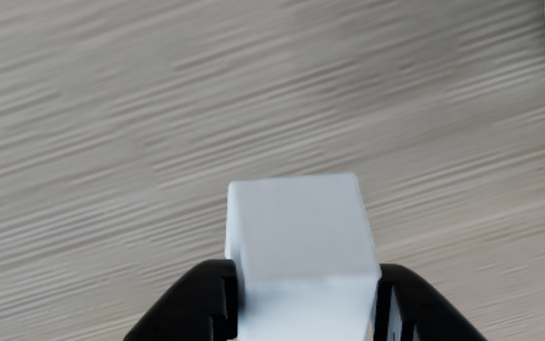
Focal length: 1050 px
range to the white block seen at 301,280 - 5.8 in
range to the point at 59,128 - 7.1 in
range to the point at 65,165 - 7.4 in
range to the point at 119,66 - 6.7 in
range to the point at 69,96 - 6.9 in
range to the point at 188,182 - 7.7 in
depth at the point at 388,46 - 6.9 in
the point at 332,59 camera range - 7.0 in
